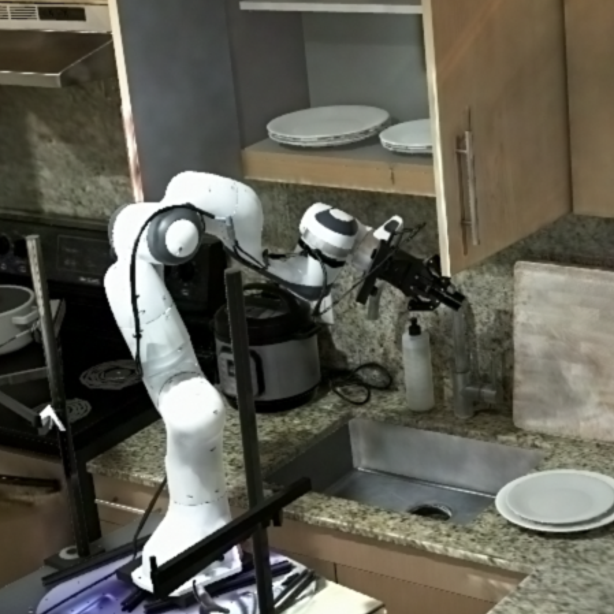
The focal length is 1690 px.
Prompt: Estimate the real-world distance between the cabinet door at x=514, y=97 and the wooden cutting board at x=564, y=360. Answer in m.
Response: 0.80

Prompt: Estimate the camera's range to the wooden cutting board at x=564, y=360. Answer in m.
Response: 3.61

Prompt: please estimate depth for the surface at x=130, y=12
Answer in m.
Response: 3.22

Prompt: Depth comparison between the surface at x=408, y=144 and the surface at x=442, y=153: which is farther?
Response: surface at x=408, y=144

